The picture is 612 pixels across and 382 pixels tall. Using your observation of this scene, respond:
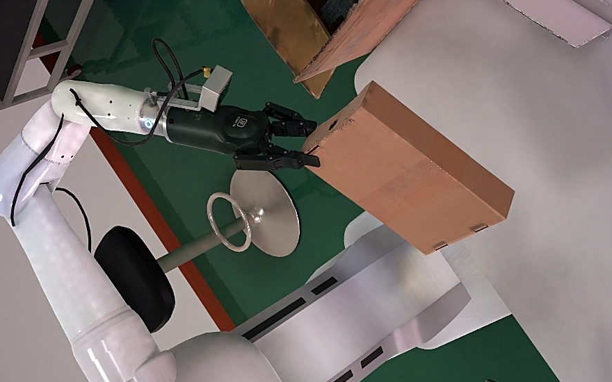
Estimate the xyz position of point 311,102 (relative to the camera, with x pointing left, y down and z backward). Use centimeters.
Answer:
(-2.0, -29.3, -260.3)

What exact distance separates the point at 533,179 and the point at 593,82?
208mm

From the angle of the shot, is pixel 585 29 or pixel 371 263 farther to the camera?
pixel 371 263

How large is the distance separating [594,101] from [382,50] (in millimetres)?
415

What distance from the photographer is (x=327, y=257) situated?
2858 millimetres

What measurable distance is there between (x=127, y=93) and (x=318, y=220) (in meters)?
1.658

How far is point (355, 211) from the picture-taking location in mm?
2656

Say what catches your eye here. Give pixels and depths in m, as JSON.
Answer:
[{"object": "small cardboard box", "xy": [427, 183], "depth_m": 1.035}]

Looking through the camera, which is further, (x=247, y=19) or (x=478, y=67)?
(x=247, y=19)

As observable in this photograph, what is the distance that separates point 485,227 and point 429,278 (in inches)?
36.33

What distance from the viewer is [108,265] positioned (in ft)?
8.761

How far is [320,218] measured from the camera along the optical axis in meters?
2.801

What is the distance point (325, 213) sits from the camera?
2.772 m

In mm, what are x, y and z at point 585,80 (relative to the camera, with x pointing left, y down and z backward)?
(-424, -169, -1198)

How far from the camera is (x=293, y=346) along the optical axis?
5.799ft

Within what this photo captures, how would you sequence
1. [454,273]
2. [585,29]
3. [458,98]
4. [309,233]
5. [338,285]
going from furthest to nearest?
[309,233]
[454,273]
[338,285]
[458,98]
[585,29]

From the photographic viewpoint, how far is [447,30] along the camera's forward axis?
52.80 inches

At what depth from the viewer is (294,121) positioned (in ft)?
3.732
